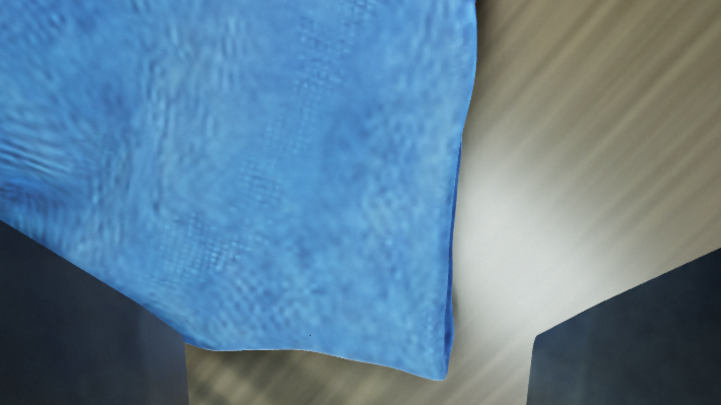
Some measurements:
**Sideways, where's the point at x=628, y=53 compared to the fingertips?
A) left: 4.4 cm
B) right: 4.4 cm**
B) right: 4.4 cm

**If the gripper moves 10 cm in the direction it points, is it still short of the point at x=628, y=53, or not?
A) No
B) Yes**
A) No

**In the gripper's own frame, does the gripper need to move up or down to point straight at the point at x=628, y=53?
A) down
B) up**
B) up

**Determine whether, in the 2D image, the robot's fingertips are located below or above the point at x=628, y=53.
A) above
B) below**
B) below

